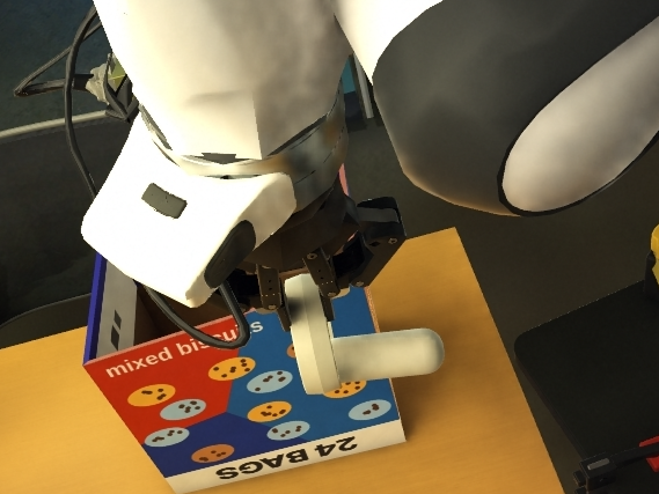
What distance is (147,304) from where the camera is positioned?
0.88 meters

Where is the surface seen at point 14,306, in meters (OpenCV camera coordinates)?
(-0.431, 0.081, 1.161)

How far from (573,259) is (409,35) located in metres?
2.07

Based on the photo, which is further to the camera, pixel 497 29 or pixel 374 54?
pixel 374 54

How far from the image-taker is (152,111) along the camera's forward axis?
0.34 meters

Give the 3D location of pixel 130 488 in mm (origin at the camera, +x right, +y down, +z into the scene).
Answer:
(-203, 247, 868)

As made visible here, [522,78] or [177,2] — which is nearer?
[522,78]

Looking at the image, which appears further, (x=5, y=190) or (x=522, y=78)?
(x=5, y=190)

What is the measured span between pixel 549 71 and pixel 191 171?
6.61 inches

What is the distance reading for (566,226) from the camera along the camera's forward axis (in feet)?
7.60

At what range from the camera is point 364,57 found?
0.968ft

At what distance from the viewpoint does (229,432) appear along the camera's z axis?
0.79m

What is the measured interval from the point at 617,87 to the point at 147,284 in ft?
0.68

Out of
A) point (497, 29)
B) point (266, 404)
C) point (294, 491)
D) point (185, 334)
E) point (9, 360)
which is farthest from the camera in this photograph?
point (9, 360)

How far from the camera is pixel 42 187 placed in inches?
41.16

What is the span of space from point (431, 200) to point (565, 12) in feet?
7.45

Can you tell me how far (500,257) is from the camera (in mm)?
2288

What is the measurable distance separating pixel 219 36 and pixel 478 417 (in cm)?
63.5

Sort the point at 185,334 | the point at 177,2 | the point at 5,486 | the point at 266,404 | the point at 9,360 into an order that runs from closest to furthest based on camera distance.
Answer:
the point at 177,2 < the point at 185,334 < the point at 266,404 < the point at 5,486 < the point at 9,360

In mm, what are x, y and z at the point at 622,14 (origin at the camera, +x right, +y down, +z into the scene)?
(81, -64, 234)

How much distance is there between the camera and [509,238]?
7.636 ft

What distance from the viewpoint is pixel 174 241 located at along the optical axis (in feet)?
1.16

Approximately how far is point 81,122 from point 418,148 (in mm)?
834
